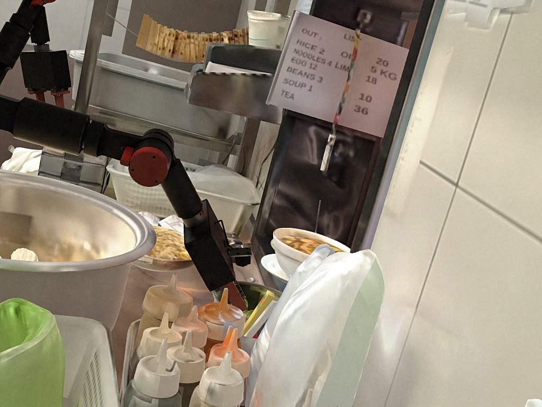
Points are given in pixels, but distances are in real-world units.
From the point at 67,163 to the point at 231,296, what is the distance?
80.5 cm

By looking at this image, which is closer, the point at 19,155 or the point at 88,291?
the point at 88,291

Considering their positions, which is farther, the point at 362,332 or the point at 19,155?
the point at 19,155

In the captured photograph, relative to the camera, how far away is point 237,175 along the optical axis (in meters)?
2.00

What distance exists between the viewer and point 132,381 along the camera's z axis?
0.79 metres

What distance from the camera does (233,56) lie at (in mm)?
1743

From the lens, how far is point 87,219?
1.26 metres

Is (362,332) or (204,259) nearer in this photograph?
(362,332)

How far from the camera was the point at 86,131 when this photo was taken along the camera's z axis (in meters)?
0.97

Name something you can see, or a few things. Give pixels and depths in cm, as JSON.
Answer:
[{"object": "tub", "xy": [259, 32], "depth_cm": 178.0}, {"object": "pale sauce bottle", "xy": [211, 386], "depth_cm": 78.2}]

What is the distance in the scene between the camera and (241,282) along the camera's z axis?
1.22 meters

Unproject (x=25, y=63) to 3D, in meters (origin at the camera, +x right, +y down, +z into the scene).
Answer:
(-0.599, -0.341, 1.699)

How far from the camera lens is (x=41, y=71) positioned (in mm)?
1662

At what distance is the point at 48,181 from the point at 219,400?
0.66m

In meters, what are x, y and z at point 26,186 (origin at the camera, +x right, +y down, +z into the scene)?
(-0.444, -0.030, 1.266)

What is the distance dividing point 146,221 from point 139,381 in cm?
45.6

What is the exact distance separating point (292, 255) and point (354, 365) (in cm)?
67.8

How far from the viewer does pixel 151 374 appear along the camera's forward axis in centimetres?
76.4
